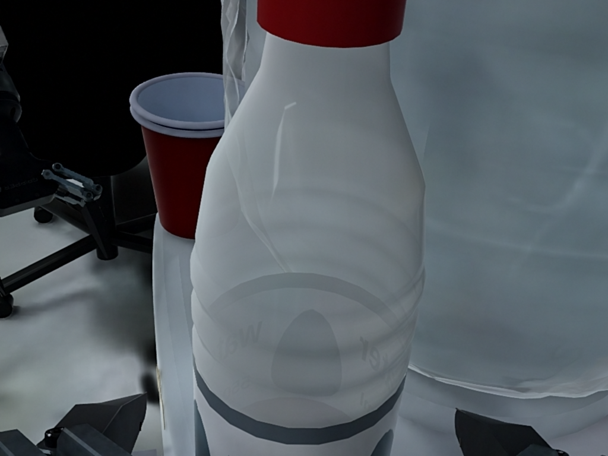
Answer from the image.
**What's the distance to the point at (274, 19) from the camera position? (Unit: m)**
Around 0.14 m.

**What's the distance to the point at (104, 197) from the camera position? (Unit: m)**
Around 1.59 m.

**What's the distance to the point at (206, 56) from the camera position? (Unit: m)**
Around 1.24 m.

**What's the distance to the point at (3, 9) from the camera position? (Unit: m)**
Around 1.05 m.

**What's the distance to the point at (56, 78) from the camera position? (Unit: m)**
Around 1.16 m.

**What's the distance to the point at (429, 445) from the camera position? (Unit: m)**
Around 0.31 m.

